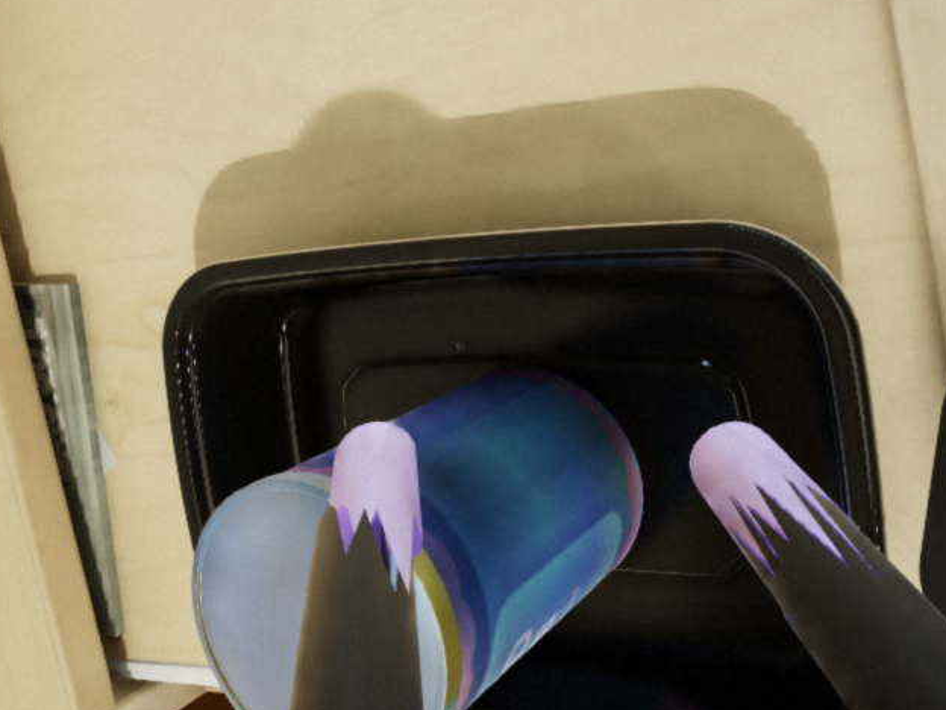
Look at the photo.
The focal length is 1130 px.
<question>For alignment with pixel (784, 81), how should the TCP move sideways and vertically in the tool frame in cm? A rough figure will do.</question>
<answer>Getting the TCP in line with pixel (784, 81) takes 10 centimeters right and 3 centimeters up.</answer>
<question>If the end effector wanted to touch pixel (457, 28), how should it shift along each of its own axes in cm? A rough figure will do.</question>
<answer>In gripper coordinates, the offset from the fingertips to pixel (457, 28) is 2 centimeters right, 4 centimeters up and 25 centimeters forward.</answer>
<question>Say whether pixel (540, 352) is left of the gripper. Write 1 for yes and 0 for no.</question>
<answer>0</answer>
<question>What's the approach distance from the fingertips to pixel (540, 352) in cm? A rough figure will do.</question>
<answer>Along the tool axis, pixel (540, 352) sits beyond the tool tip by 23 centimeters.</answer>
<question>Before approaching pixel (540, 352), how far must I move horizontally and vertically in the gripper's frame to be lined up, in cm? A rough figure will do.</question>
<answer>In the end effector's frame, pointing the fingers straight at pixel (540, 352) calls for a shift of 5 centimeters right and 6 centimeters down.</answer>
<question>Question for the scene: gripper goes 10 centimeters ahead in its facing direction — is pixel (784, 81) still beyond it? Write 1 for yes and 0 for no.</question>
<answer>1</answer>
